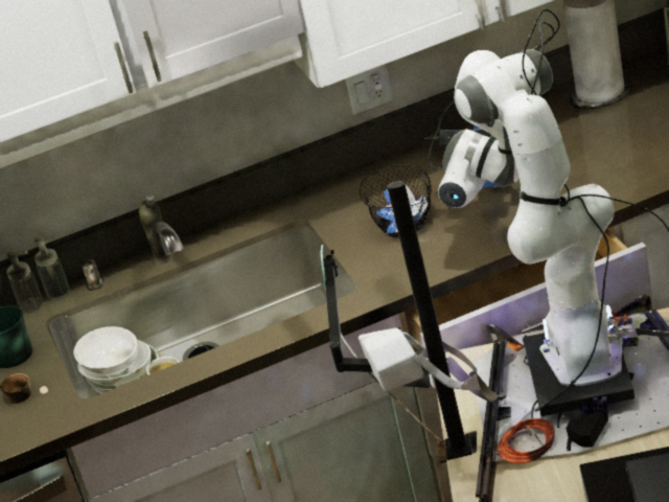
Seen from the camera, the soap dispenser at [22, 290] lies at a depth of 4.52 m.
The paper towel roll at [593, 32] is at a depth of 4.67 m.
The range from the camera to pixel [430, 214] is 4.55 m.
